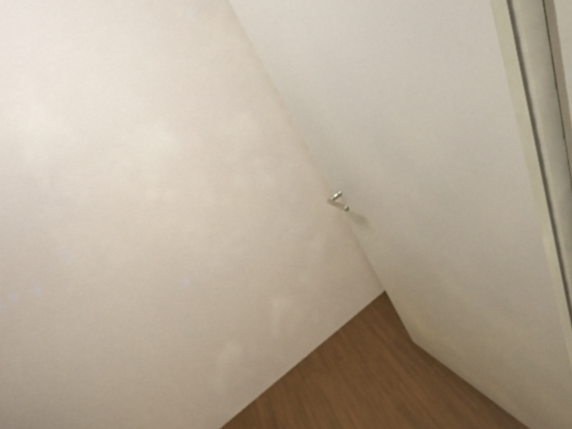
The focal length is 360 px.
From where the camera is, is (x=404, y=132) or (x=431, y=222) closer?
(x=404, y=132)

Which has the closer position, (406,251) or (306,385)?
(406,251)

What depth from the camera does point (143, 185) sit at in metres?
1.53

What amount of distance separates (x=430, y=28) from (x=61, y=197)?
4.524 ft

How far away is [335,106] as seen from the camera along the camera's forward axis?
90.2cm

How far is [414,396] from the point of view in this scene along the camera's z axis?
155.3 centimetres

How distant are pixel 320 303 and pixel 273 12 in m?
1.48

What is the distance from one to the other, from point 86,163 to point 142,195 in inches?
8.01

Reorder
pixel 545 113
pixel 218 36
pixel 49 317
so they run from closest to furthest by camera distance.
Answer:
pixel 545 113
pixel 218 36
pixel 49 317

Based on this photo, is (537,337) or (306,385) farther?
(306,385)

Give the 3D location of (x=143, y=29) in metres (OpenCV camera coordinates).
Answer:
(-0.460, -0.646, 1.345)

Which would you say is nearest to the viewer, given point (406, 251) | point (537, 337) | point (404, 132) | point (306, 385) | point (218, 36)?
point (404, 132)

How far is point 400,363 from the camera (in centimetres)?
170.2

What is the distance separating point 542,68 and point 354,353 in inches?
67.27

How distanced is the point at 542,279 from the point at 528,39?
0.47 m

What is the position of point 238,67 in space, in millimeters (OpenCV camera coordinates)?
(-162, -585, 1463)

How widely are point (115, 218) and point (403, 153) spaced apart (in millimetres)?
1161

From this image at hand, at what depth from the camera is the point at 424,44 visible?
0.53 meters

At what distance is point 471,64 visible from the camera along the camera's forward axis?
0.47m

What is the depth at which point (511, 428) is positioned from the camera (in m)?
1.25

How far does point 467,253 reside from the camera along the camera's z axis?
0.82m

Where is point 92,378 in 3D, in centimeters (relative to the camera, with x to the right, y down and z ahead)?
(-70.0, 62.2, 174.6)

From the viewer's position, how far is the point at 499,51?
0.42 metres
